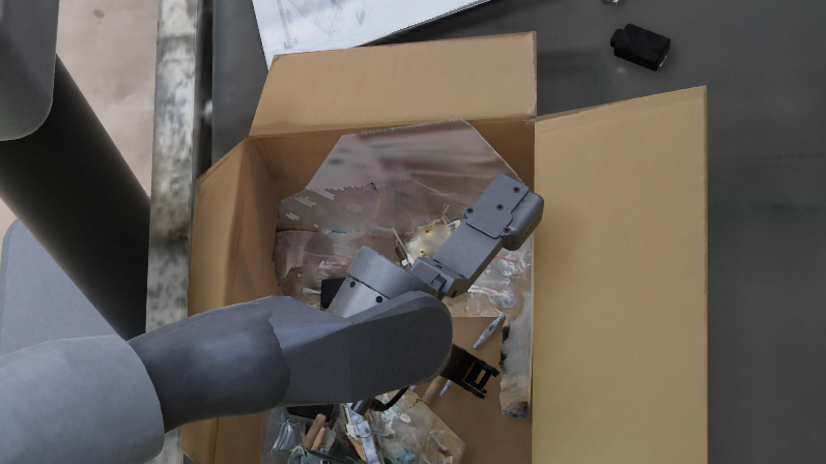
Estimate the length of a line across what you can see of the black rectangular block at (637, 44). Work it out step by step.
Physical size ≈ 5.1 cm
Edges: (612, 35), (666, 56)
Size in the image = √((666 − 612)² + (56 − 35)²) = 58 px
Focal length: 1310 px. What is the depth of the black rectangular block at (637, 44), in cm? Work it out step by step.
Depth = focal length × physical size / size in the image = 1310 × 5.1 / 58 = 115.2 cm
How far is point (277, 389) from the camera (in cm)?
76.7
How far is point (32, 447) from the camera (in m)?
0.674
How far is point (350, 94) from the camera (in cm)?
110.0
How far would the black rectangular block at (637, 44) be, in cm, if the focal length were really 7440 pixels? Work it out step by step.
Depth = focal length × physical size / size in the image = 7440 × 5.1 / 58 = 654.2 cm
